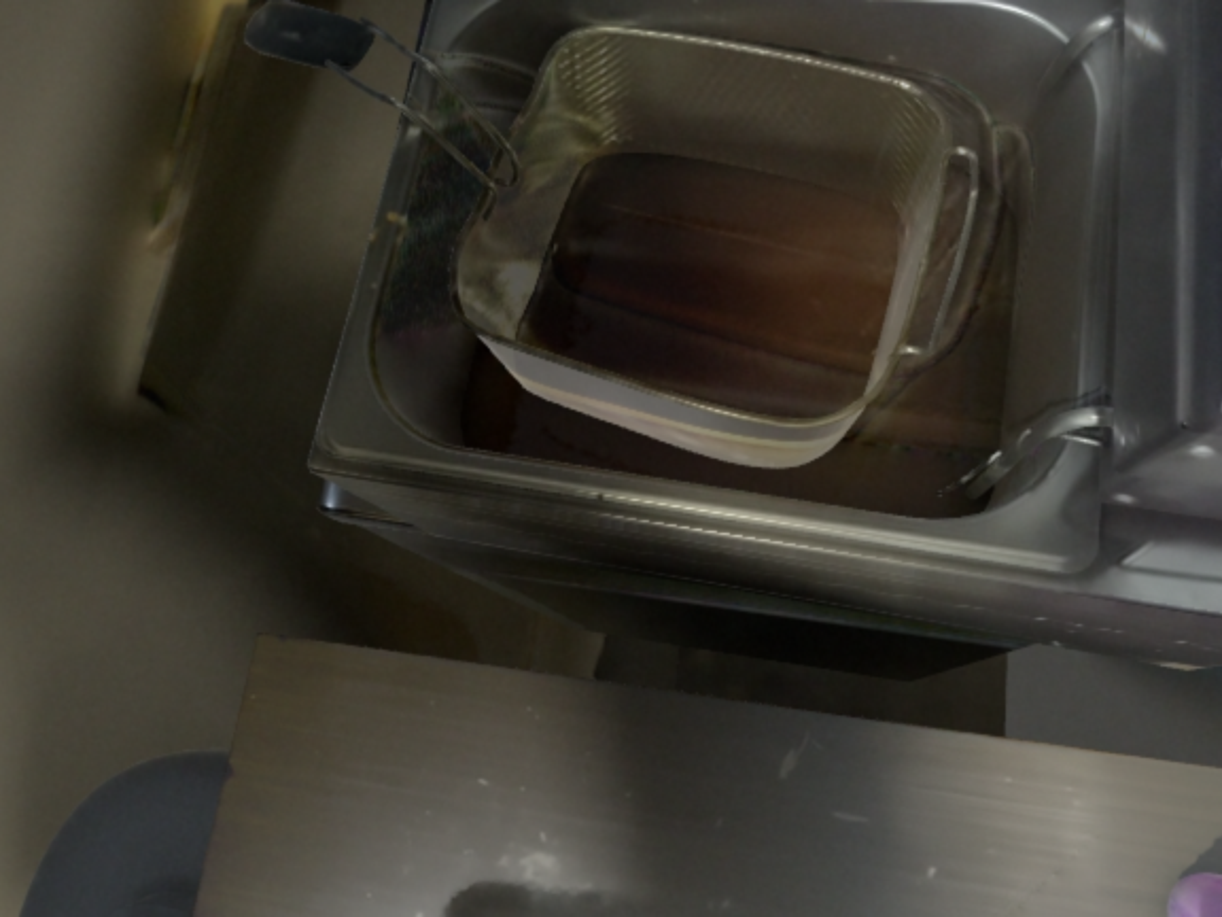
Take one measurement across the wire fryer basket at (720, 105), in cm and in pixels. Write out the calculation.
Physical span ≈ 19.4 cm
Opposite edges: (553, 402), (629, 25)
Apparent span = √((629 − 553)² + (402 − 25)²) = 385 px
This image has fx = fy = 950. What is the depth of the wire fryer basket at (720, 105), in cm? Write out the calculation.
Depth = focal length × physical span / apparent span = 950 × 19.4 / 385 = 47.9 cm
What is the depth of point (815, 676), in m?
1.383
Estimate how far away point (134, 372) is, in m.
1.710
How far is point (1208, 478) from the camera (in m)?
0.307
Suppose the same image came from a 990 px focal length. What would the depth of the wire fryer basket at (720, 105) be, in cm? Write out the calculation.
Depth = focal length × physical span / apparent span = 990 × 19.4 / 385 = 49.9 cm
